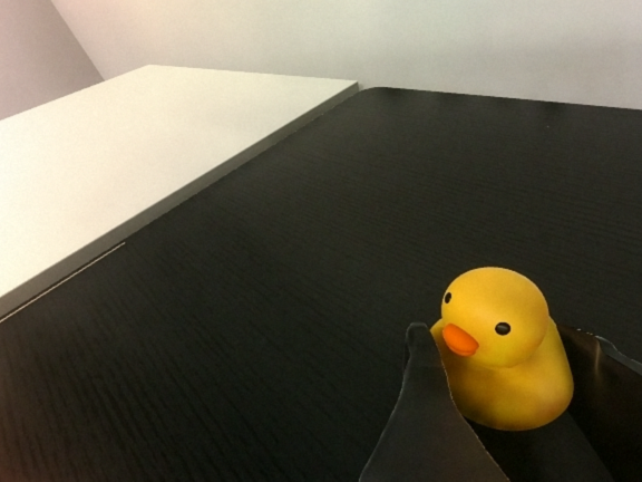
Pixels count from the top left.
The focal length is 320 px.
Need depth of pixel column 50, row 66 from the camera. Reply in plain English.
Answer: Relative to the camera, pixel column 50, row 66 sits at a depth of 116.1 cm.
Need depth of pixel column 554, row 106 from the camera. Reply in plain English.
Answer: Relative to the camera, pixel column 554, row 106 sits at a depth of 27.5 cm.
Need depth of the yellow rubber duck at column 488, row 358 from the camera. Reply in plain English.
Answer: Relative to the camera, the yellow rubber duck at column 488, row 358 sits at a depth of 8.3 cm.
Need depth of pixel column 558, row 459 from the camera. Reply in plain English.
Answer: Relative to the camera, pixel column 558, row 459 sits at a depth of 10.6 cm.
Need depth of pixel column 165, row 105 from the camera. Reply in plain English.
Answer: Relative to the camera, pixel column 165, row 105 sits at a depth of 54.2 cm.
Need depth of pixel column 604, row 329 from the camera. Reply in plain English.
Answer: Relative to the camera, pixel column 604, row 329 sits at a depth of 13.1 cm.
